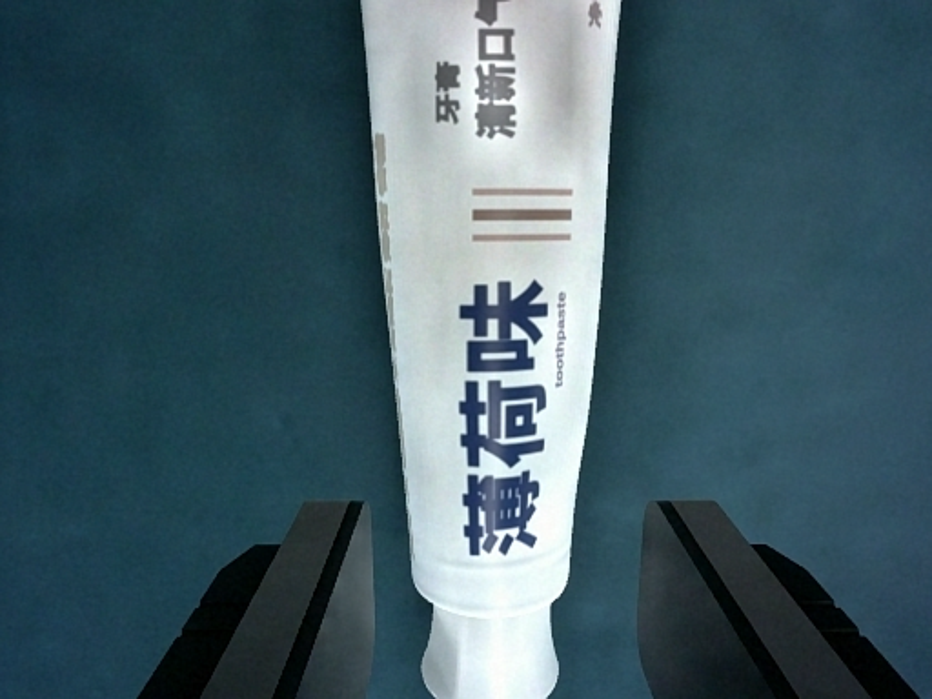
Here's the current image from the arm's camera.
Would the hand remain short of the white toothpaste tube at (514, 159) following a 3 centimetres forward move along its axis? Yes.
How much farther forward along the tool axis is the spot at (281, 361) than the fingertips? ~8.7 centimetres.
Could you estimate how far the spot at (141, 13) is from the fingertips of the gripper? ~13.6 centimetres.
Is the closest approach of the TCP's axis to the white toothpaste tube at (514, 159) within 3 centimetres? No.
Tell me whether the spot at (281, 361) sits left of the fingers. Yes.
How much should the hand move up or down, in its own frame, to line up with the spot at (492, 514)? 1.8 centimetres down.
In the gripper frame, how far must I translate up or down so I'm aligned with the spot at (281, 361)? 0.3 centimetres up.
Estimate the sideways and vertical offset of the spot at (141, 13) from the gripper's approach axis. 7.1 centimetres left / 7.7 centimetres up.
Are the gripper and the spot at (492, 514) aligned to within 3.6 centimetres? Yes.
